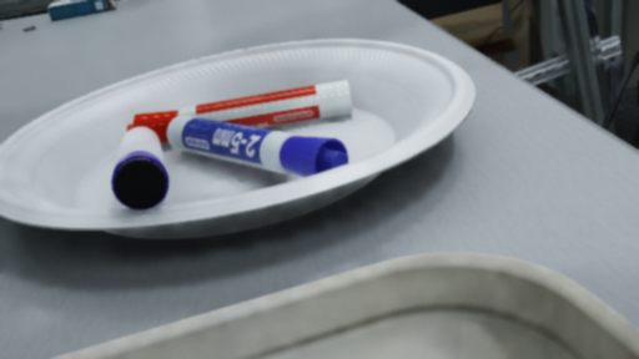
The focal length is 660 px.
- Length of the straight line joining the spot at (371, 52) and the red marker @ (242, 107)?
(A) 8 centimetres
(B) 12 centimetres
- (A)
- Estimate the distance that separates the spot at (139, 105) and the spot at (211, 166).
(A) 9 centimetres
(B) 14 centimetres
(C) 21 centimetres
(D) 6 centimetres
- (A)
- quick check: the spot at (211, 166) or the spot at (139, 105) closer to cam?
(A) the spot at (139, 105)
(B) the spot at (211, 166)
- (B)
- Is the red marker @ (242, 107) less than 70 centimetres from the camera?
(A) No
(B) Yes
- (B)
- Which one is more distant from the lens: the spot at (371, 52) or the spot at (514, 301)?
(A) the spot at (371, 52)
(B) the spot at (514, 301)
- (A)
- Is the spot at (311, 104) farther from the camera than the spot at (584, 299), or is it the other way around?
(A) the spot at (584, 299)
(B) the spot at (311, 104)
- (B)
